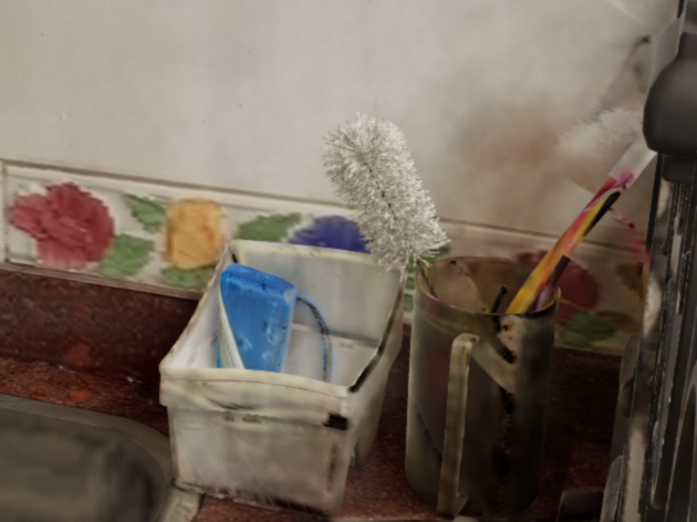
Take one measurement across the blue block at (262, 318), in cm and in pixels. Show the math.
Real span: about 5.1 cm
Edge pixels: (218, 314), (292, 321)
Span in the image = sqrt((292 - 218)^2 + (321 - 314)^2) = 74 px
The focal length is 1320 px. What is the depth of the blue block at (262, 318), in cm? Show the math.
Distance = focal length * real span / span in the image = 1320 * 5.1 / 74 = 91.0 cm
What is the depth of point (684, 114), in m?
0.33
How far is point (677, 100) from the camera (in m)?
0.33
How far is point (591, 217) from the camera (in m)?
0.82
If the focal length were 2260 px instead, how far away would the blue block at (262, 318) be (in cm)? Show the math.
Distance = focal length * real span / span in the image = 2260 * 5.1 / 74 = 155.8 cm
